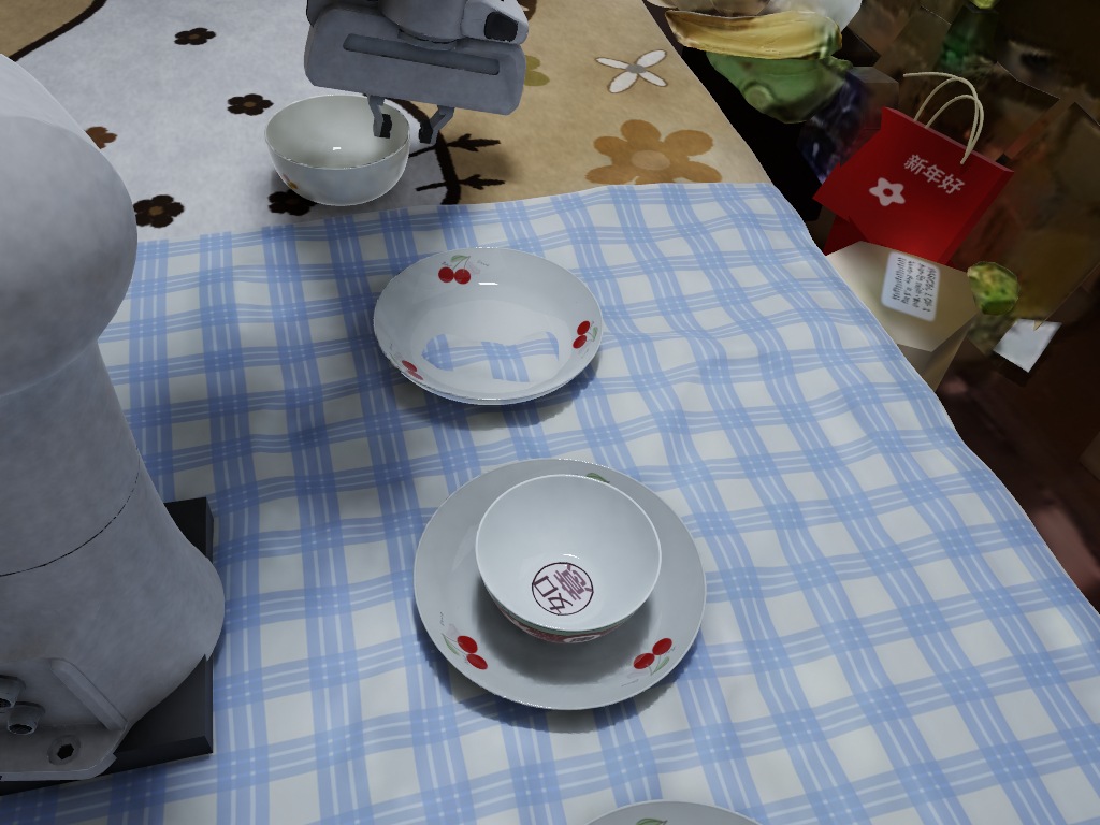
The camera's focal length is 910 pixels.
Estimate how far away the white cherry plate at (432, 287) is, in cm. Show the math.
Physical span ≈ 19.0 cm
Edges: (373, 326), (603, 326)
Span in the image = 603 - 373 = 230 px
Depth = focal length · physical span / span in the image = 910 · 19.0 / 230 = 75.2 cm
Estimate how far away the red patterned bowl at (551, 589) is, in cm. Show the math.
Physical span ≈ 11.3 cm
Edges: (504, 493), (629, 617)
Span in the image = √((629 - 504)² + (617 - 493)²) = 176 px
Depth = focal length · physical span / span in the image = 910 · 11.3 / 176 = 58.4 cm
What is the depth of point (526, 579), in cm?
60.5
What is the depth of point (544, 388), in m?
0.73
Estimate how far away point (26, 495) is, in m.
0.39
